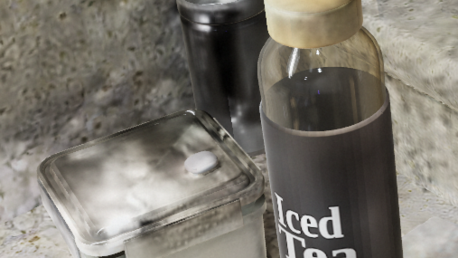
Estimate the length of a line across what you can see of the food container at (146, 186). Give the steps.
True span ≈ 12.5 cm
Opposite edges: (67, 246), (264, 179)
Span in the image = √((264 - 67)² + (246 - 179)²) = 208 px
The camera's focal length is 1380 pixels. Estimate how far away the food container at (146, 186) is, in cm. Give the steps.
Distance from the camera = focal length × true span / span in the image = 1380 × 12.5 / 208 = 82.9 cm
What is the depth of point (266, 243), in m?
0.913
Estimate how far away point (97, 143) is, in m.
0.911
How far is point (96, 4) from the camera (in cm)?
95.1
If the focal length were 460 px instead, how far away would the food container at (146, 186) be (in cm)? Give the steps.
Distance from the camera = focal length × true span / span in the image = 460 × 12.5 / 208 = 27.6 cm
